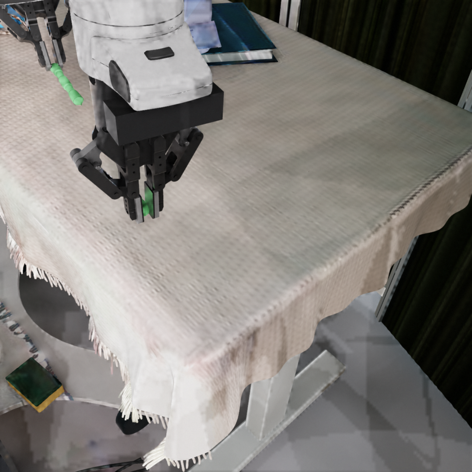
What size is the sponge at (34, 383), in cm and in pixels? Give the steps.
Physical span ≈ 10.2 cm
Edge pixels: (17, 368), (53, 400)
Span in pixels = √((53 - 17)² + (400 - 368)²) = 48 px
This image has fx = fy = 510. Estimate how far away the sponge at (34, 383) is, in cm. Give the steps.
Distance = focal length · physical span / span in pixels = 510 · 10.2 / 48 = 108.4 cm
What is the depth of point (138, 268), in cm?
51.9
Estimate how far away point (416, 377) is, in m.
1.300
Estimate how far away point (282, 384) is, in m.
1.005
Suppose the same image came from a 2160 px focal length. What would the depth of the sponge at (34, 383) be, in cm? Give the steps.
Distance = focal length · physical span / span in pixels = 2160 · 10.2 / 48 = 459.0 cm
